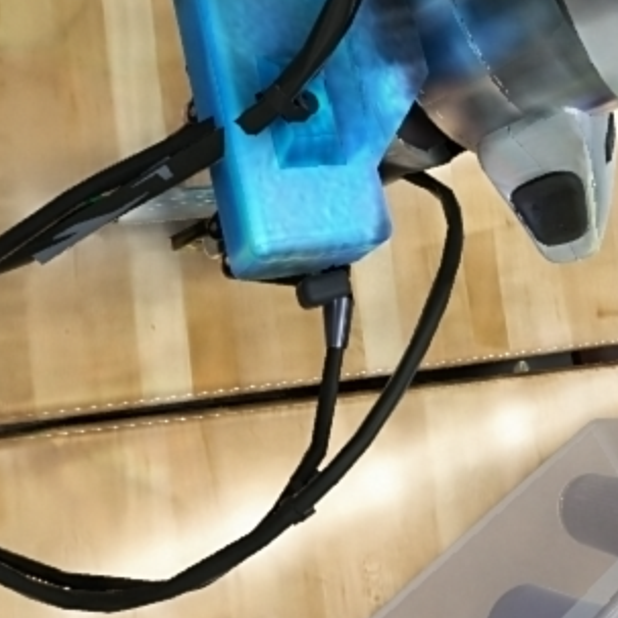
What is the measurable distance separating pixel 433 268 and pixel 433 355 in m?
0.058

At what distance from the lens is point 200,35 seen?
136mm

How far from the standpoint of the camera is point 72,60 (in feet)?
1.121

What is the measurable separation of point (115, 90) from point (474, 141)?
0.785 ft

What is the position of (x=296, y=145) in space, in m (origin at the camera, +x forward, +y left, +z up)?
(0.133, 0.002, 0.036)

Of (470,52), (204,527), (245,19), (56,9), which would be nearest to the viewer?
(245,19)

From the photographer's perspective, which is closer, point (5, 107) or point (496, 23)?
point (496, 23)

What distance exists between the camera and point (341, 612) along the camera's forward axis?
0.329m

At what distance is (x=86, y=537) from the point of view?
30.6 centimetres

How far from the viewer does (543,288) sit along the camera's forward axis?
1.291ft

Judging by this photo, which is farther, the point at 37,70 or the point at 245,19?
the point at 37,70

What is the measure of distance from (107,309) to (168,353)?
0.040 metres

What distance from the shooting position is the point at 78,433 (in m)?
0.313

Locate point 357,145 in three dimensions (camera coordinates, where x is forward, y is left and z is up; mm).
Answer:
(143, -13, 39)

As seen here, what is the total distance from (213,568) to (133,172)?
0.343 feet

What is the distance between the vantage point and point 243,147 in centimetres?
13.0

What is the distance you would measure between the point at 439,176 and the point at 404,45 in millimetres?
238

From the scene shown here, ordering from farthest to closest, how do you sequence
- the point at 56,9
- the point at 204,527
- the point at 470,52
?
the point at 56,9 → the point at 204,527 → the point at 470,52

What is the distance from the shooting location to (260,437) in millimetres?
334

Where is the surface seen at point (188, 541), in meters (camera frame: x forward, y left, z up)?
(0.317, 0.064, -0.129)

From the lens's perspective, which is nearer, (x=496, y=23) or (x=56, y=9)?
(x=496, y=23)

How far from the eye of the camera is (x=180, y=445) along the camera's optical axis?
32.4 centimetres

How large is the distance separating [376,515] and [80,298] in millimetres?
210
